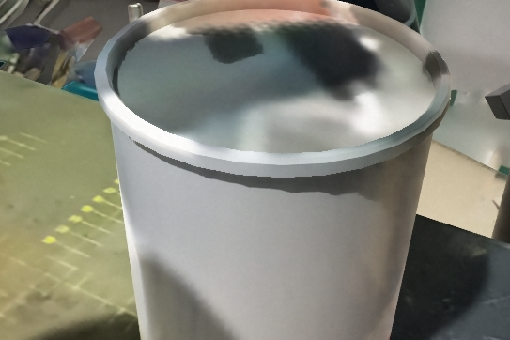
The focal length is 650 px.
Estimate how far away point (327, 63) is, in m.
0.232
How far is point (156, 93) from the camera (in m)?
0.208
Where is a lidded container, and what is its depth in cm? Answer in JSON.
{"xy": [251, 167], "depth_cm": 17.3}
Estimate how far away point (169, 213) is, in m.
0.197
